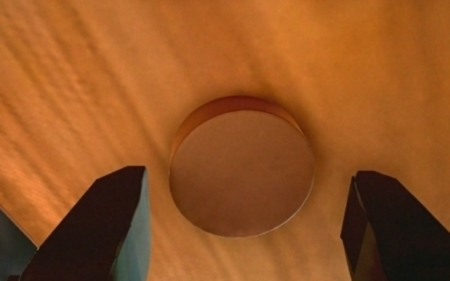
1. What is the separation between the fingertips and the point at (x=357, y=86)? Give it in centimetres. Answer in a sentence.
The gap between the jaw tips and the point at (x=357, y=86) is about 4.3cm.
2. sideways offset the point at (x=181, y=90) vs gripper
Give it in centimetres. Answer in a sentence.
Compared with the fingertips, the point at (x=181, y=90) sits off to the side by 1.8cm to the left.
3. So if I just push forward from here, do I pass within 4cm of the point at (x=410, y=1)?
No.
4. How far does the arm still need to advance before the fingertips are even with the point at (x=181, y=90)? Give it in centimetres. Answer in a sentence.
Moving straight along its axis, the tool tip reaches the level of the point at (x=181, y=90) after 2.0cm.
